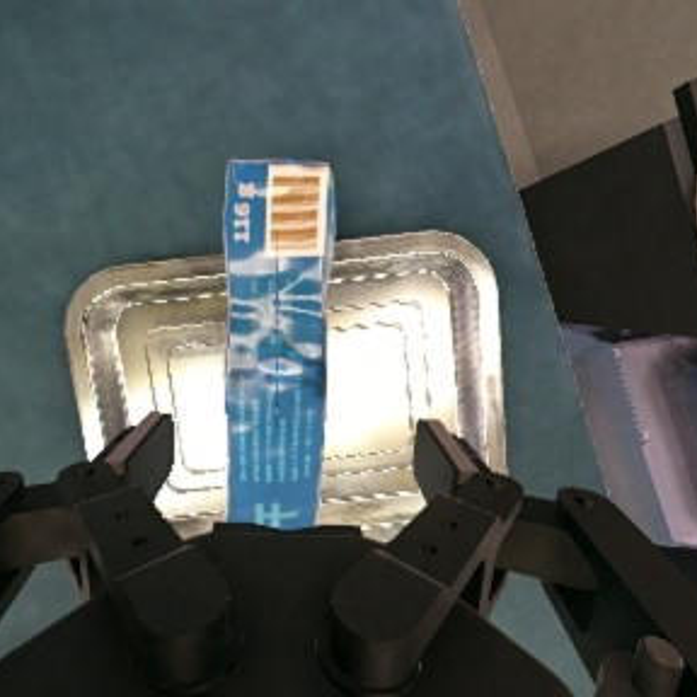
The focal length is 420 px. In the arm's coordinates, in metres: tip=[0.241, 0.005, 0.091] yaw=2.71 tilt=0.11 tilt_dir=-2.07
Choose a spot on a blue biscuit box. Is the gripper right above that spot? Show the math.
Blue biscuit box: pixel (265, 417)
Where the gripper would land: (296, 398)
Gap right in the picture ≈ -0.016 m
Gap up in the picture ≈ -0.009 m
Picture right, in the arm's axes = (cos(yaw), sin(yaw)) = (cos(2.71), sin(2.71)) = (-0.908, 0.418)
Picture up, in the arm's axes = (-sin(yaw), cos(yaw)) = (-0.418, -0.908)
Move = gap right × picture right + gap up × picture up = -0.016 × (-0.908, 0.418) + (-0.009) × (-0.418, -0.908) = (0.018, 0.001) m
Goal = tip + move = (0.241, 0.005) + (0.018, 0.001) = (0.259, 0.006) m
Length of the move = √(0.018² + 0.001²) = 0.018 m
Lined up (within 0.02 m)? 0.018 < 0.02, so yes
